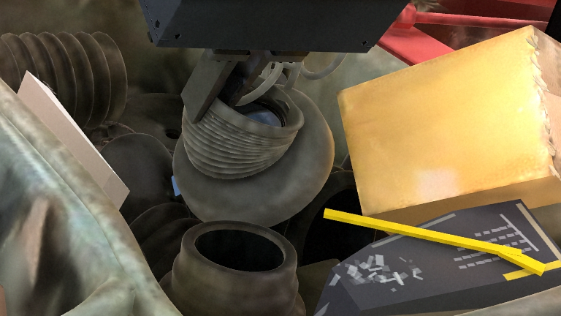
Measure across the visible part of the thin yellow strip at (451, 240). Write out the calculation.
True size ~ 14.3 cm
Edges: (334, 209), (545, 266)
Size in the image = sqrt((545 - 334)**2 + (266 - 209)**2) = 219 px
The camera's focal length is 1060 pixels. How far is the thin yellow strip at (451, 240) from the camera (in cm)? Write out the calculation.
Distance = focal length * true size / size in the image = 1060 * 14.3 / 219 = 69.2 cm
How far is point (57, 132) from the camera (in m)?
0.77
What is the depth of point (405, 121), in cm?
77.7
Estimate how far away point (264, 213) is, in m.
0.73
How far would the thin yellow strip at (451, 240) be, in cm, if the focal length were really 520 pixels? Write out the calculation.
Distance = focal length * true size / size in the image = 520 * 14.3 / 219 = 34.0 cm
